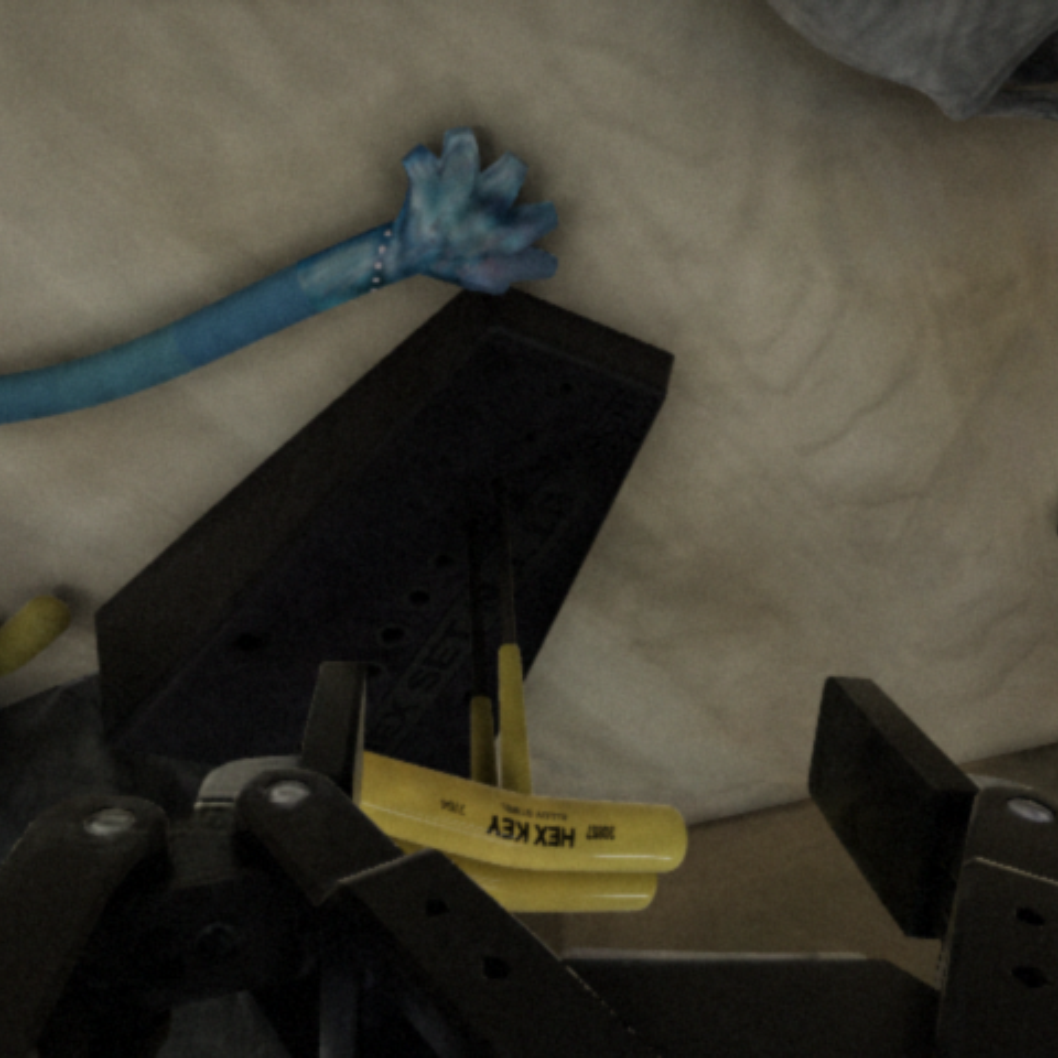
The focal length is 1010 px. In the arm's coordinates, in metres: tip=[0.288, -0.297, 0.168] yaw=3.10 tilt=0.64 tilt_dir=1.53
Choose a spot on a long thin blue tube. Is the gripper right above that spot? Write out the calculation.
Long thin blue tube: pixel (472, 206)
Where the gripper would land: (546, 272)
Offset right in the picture: about -0.019 m
Offset up in the picture: about 0.026 m
Picture right, in the arm's axes = (cos(yaw), sin(yaw)) = (cos(3.10), sin(3.10)) = (-0.999, 0.042)
Picture up, in the arm's axes = (-sin(yaw), cos(yaw)) = (-0.042, -0.999)
Move = offset right * picture right + offset up * picture up = -0.019 * (-0.999, 0.042) + 0.026 * (-0.042, -0.999) = (0.018, -0.027) m
New position = tip + move = (0.288, -0.297) + (0.018, -0.027) = (0.306, -0.324) m
Distance to move = sqrt(0.018^2 + (-0.027)^2) = 0.032 m
Lined up (within 0.02 m)? 0.032 >= 0.02, so no
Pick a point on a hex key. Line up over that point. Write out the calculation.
Hex key: pixel (448, 807)
Where the gripper would land: (546, 272)
Offset right in the picture: about -0.020 m
Offset up in the picture: about -0.038 m
Picture right, in the arm's axes = (cos(yaw), sin(yaw)) = (cos(3.10), sin(3.10)) = (-0.999, 0.042)
Picture up, in the arm's axes = (-sin(yaw), cos(yaw)) = (-0.042, -0.999)
Move = offset right * picture right + offset up * picture up = -0.020 * (-0.999, 0.042) + (-0.038) * (-0.042, -0.999) = (0.022, 0.037) m
New position = tip + move = (0.288, -0.297) + (0.022, 0.037) = (0.310, -0.260) m
Distance to move = sqrt(0.022^2 + 0.037^2) = 0.043 m
Lined up before the move (within 0.02 m)? 0.043 >= 0.02, so no
